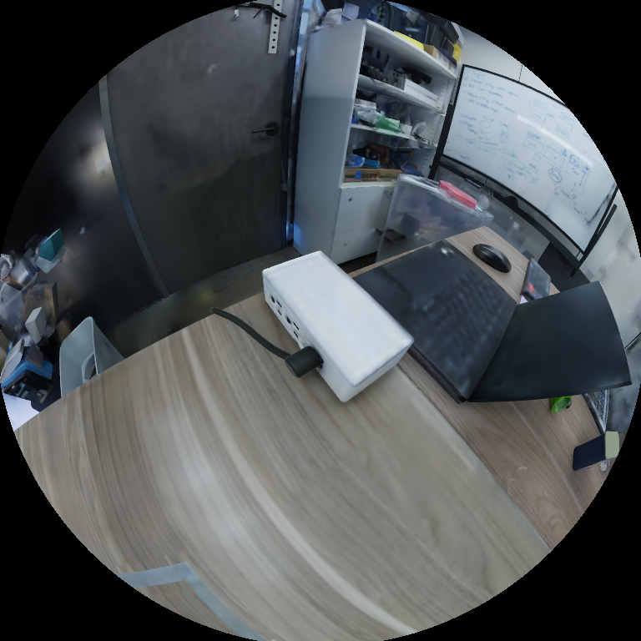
Seen from the camera, the black laptop at column 500, row 334 lies at a depth of twenty-eight centimetres.
Seen from the camera, the white power strip box at column 332, row 310 lies at a depth of nineteen centimetres.
Seen from the camera, the black computer mouse at column 495, row 255 lies at a depth of forty-two centimetres.
Seen from the camera, the point at column 191, row 394 lies at a depth of seventeen centimetres.
Seen from the camera, the point at column 130, row 406 lies at a depth of fifteen centimetres.
Seen from the camera, the point at column 288, row 290 lies at a depth of twenty centimetres.
A straight line from the black laptop at column 500, row 334 to the white power strip box at column 332, row 310 would be twenty-nine centimetres long.
Of the point at column 239, row 408 and the point at column 504, row 315, the camera is farther from the point at column 504, row 315.
